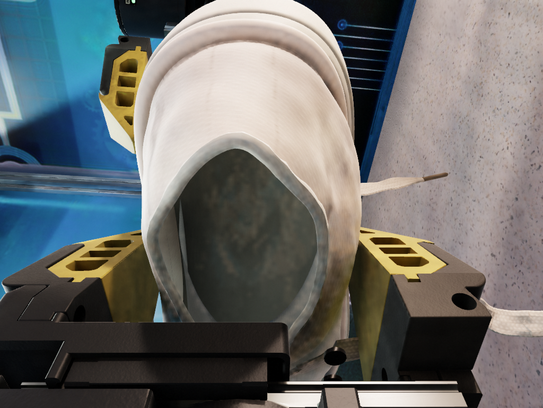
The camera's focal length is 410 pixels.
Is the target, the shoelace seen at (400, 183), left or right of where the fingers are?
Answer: right
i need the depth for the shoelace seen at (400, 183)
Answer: about 0.245 m
